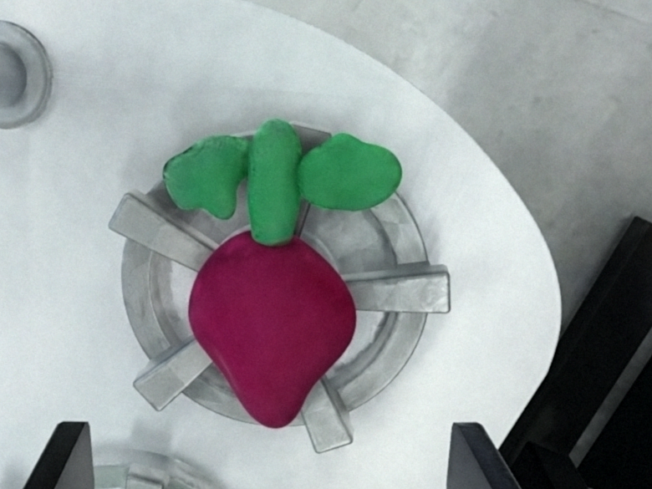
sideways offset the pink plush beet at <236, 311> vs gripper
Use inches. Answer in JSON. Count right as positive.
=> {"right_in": -0.4}
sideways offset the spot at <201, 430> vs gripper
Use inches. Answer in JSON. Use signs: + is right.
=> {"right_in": -1.2}
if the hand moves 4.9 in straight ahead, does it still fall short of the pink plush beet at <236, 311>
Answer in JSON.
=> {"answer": false}
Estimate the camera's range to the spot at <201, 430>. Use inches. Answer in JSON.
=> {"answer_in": 11.9}
